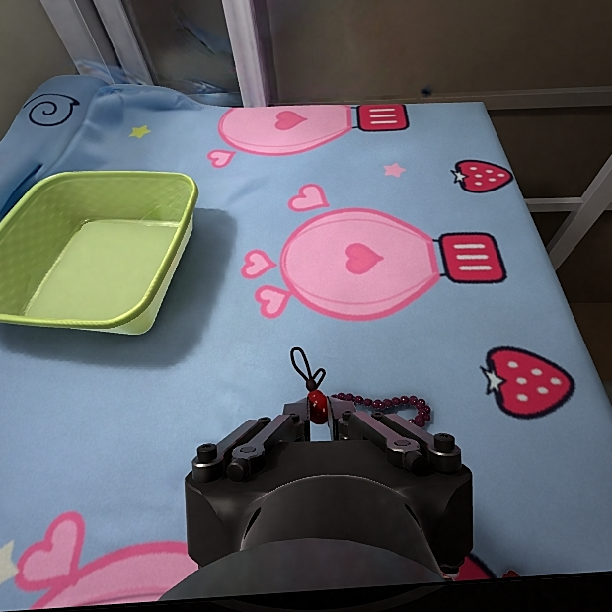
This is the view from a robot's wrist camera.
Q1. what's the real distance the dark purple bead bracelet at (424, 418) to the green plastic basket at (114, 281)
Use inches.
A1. Approximately 12.5 inches.

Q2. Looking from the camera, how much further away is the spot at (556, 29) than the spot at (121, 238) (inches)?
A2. Approximately 5.3 inches.

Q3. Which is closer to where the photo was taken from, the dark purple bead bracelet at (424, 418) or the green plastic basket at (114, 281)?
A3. The dark purple bead bracelet.

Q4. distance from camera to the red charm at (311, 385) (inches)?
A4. Approximately 9.1 inches.

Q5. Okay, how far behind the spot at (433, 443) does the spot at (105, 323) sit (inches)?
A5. Approximately 6.2 inches.

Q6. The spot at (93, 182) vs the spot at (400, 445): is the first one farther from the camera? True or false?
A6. True.

